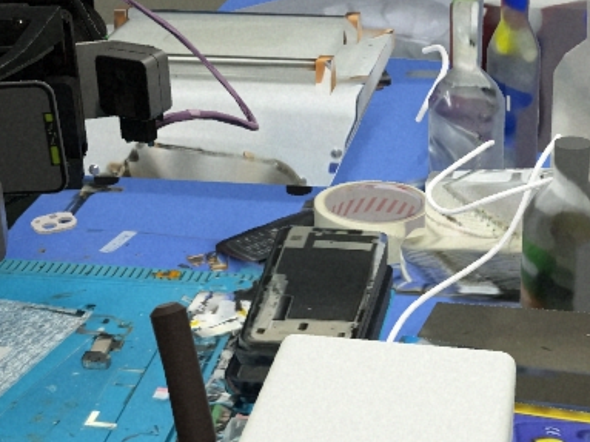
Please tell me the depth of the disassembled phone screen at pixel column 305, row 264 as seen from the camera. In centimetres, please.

88.9

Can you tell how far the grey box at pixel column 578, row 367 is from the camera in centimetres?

80.5

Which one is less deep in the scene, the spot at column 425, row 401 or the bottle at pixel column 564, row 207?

spot at column 425, row 401

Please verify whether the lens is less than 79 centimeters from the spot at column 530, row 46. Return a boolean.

false

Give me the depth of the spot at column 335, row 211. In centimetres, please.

104.1

